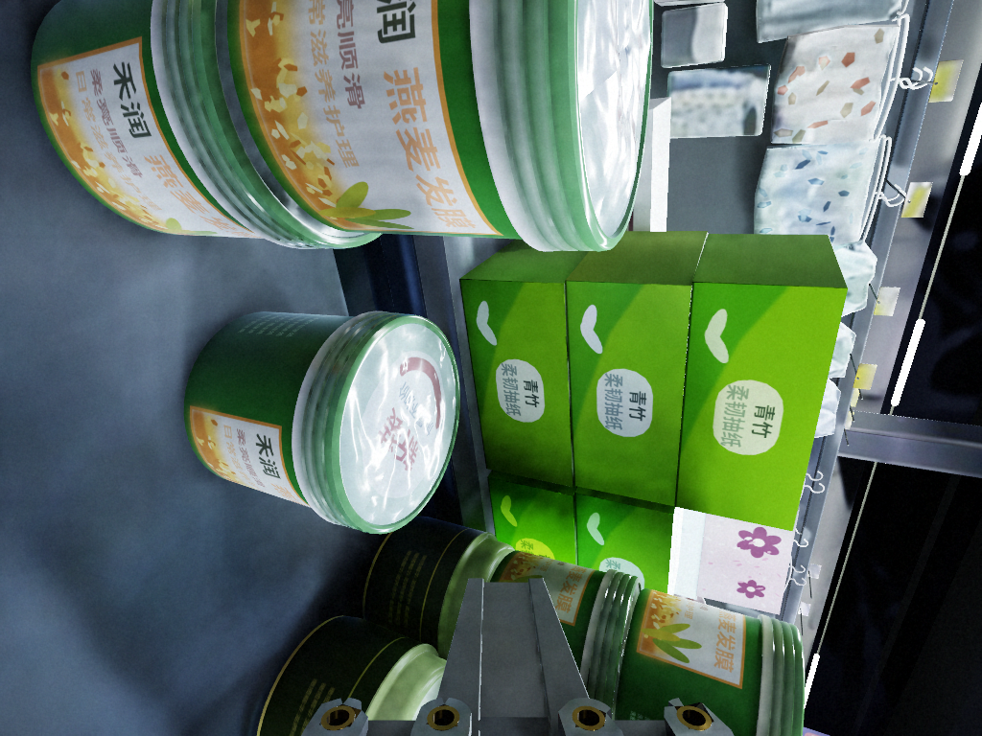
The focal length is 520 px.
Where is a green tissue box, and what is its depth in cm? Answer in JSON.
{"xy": [648, 356], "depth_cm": 35.8}
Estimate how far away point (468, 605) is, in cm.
14.3
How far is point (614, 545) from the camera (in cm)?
45.9
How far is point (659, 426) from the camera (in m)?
0.382
